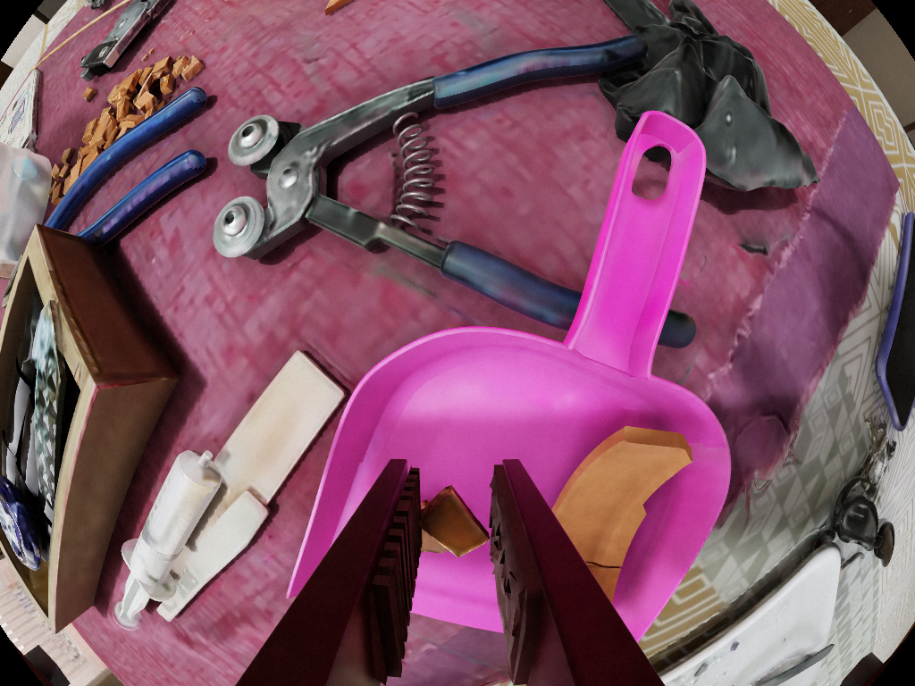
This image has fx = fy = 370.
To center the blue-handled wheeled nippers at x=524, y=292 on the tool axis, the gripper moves 21 mm to the right and 51 mm up.
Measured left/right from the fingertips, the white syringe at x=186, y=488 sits 95 mm to the left.
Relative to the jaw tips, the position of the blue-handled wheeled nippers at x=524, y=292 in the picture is higher.
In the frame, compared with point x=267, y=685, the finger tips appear higher.
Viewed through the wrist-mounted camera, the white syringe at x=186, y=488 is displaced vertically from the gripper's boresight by 15 mm down.
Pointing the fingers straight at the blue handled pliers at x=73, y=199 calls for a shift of 212 mm to the left and 115 mm up.
